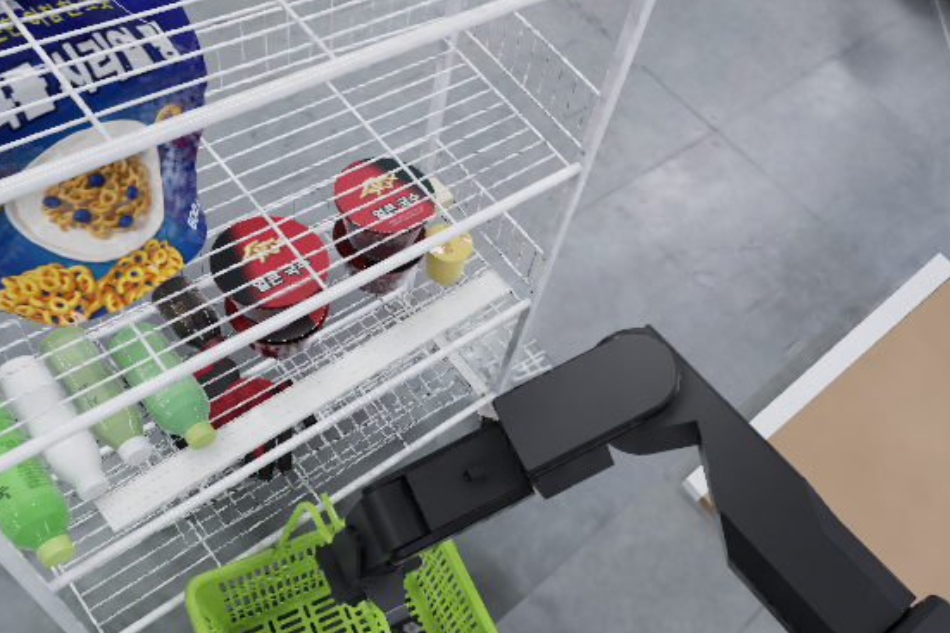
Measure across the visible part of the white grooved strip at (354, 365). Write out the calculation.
Actual size ≈ 56.7 cm
Edge pixels: (104, 517), (497, 280)
Size in pixels = √((497 - 104)² + (517 - 280)²) = 459 px
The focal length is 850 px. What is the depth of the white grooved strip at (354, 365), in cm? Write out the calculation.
Depth = focal length · actual size / size in pixels = 850 · 56.7 / 459 = 105.0 cm
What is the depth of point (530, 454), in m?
0.742
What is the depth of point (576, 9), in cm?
217.0
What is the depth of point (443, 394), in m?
1.514
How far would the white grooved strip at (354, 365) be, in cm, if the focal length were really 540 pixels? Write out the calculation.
Depth = focal length · actual size / size in pixels = 540 · 56.7 / 459 = 66.7 cm
